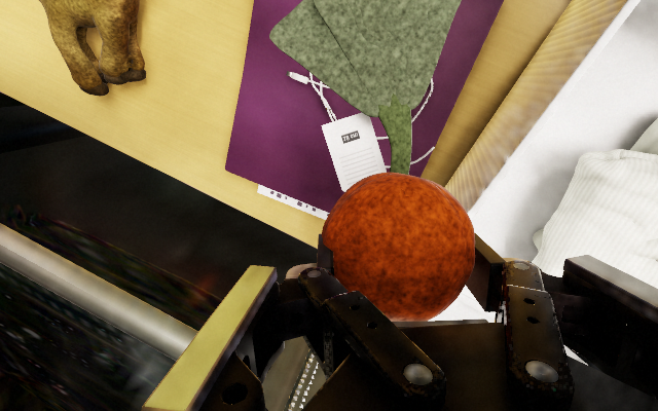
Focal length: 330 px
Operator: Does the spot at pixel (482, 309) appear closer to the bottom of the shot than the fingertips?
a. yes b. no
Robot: a.
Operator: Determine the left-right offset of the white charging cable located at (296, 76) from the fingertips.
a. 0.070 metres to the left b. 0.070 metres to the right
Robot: a.
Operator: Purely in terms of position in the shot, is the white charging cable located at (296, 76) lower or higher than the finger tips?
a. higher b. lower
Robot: a.
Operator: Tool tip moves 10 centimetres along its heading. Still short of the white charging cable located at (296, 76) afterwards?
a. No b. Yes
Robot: b.
